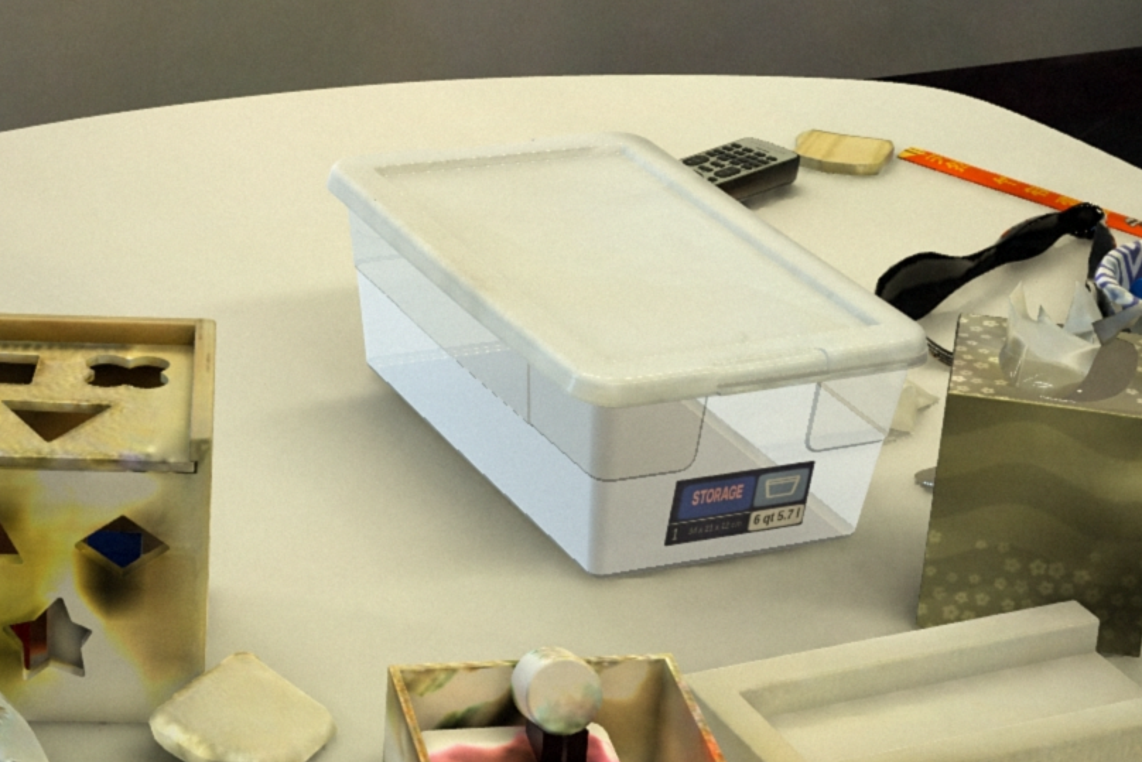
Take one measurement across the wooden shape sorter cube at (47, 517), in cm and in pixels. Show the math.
Real span ≈ 19.6 cm
Opposite edges: (42, 720), (53, 314)
Span in pixels = √((53 - 42)² + (720 - 314)²) = 406 px
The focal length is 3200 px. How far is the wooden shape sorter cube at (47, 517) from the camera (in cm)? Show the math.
Distance from the camera = focal length · real span / span in pixels = 3200 · 19.6 / 406 = 154.5 cm
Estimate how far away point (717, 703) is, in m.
1.455
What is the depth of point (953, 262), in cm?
199.1
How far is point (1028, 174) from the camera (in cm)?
224.1
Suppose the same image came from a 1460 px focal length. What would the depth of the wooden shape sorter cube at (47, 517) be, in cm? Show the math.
Distance from the camera = focal length · real span / span in pixels = 1460 · 19.6 / 406 = 70.5 cm
